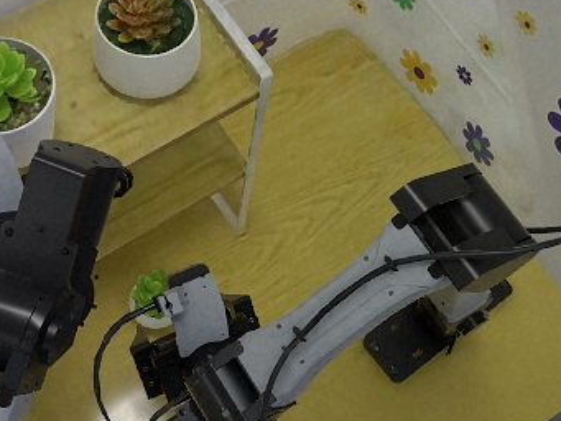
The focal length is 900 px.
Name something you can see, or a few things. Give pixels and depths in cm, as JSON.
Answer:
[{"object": "red green succulent", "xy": [143, 13], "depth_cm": 77.5}]

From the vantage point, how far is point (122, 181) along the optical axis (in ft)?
1.989

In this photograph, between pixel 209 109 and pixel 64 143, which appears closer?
pixel 64 143

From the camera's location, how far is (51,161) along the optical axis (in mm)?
562

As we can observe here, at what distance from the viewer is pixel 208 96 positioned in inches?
33.27

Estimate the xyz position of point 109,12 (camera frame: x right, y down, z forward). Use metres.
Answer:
(-0.154, -0.179, 0.808)

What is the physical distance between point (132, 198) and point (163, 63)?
235 mm

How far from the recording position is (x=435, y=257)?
0.680 meters

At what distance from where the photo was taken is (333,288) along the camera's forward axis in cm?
71.9

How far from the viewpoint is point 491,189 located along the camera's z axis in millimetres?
754

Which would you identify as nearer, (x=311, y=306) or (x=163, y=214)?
(x=311, y=306)

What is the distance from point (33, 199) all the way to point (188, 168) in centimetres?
44.2

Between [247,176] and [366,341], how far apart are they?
0.253 metres

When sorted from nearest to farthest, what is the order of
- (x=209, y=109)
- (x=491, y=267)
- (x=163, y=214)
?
(x=491, y=267), (x=209, y=109), (x=163, y=214)

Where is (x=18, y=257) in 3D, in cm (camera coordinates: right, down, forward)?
(-16.7, 3.0, 57.4)

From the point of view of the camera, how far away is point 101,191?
0.589 meters

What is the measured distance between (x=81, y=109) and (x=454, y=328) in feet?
1.568

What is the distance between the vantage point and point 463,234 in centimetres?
74.0
